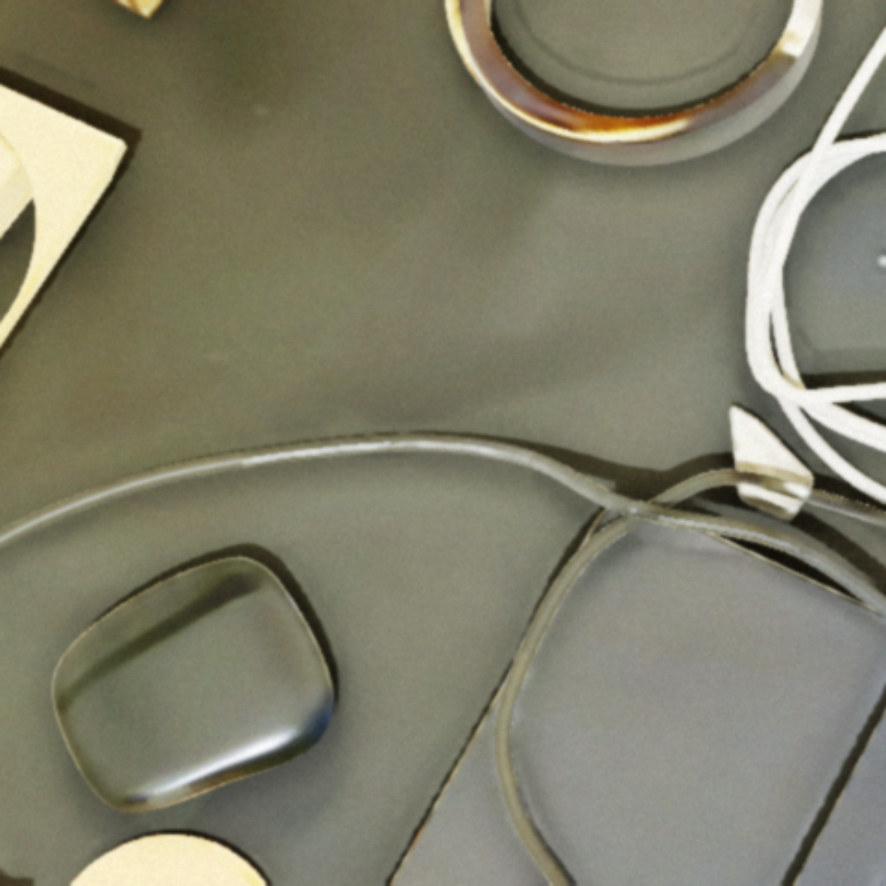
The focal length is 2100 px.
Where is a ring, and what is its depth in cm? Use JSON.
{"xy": [665, 148], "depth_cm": 52.1}
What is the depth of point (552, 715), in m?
0.46
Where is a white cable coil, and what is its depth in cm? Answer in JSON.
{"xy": [818, 161], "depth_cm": 51.0}
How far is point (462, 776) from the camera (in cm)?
46.1
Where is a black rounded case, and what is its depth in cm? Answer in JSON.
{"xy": [205, 665], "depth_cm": 47.8}
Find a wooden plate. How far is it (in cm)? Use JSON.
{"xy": [69, 181], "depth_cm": 52.8}
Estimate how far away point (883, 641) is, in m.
0.46
